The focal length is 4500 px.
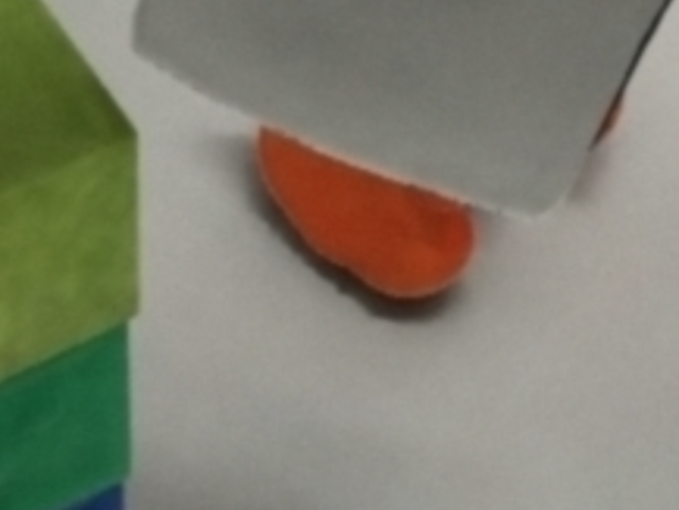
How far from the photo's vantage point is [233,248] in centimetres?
102.7

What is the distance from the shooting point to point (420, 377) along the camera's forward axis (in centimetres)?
100.7

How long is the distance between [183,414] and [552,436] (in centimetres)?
8.2

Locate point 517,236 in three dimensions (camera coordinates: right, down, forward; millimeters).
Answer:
(41, -4, 1031)

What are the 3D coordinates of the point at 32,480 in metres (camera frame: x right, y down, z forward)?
(-0.057, 0.042, 0.843)

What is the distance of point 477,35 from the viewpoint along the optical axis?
0.589 metres

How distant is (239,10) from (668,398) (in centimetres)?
42.9

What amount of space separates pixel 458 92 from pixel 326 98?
0.017m

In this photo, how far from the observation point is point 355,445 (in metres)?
0.995

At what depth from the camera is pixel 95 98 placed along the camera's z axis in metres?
0.779

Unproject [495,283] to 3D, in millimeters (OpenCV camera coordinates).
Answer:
(36, 6, 1023)

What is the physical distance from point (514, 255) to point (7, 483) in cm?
21.8

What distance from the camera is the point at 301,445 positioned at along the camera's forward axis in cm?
99.5

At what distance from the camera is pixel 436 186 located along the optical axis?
0.597 meters

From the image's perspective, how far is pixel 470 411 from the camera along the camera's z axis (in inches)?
39.43

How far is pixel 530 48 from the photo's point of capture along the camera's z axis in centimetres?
58.9
